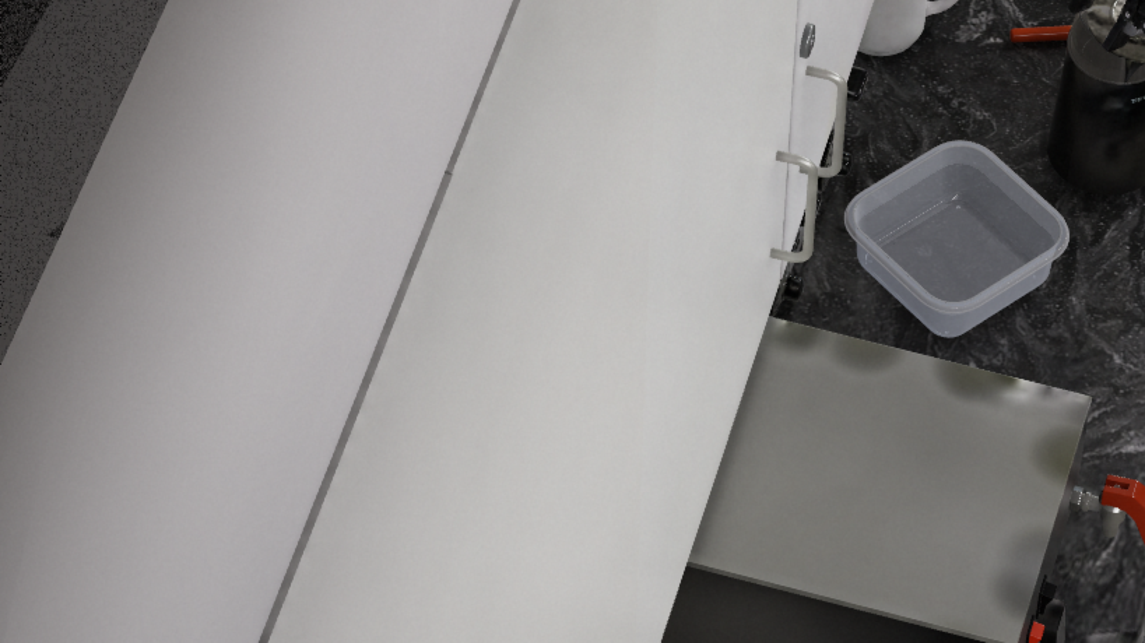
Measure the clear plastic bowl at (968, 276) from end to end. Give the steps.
Real size ≈ 14.7 cm
Endpoints: (893, 172), (1019, 297)
Apparent size = √((1019 - 893)² + (297 - 172)²) = 177 px
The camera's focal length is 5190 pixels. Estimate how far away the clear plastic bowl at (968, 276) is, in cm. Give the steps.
Distance = focal length · real size / apparent size = 5190 · 14.7 / 177 = 431.0 cm
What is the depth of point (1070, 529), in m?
4.103
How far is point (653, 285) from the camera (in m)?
3.089
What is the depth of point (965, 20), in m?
4.466
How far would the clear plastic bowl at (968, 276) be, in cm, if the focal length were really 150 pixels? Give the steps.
Distance = focal length · real size / apparent size = 150 · 14.7 / 177 = 12.5 cm
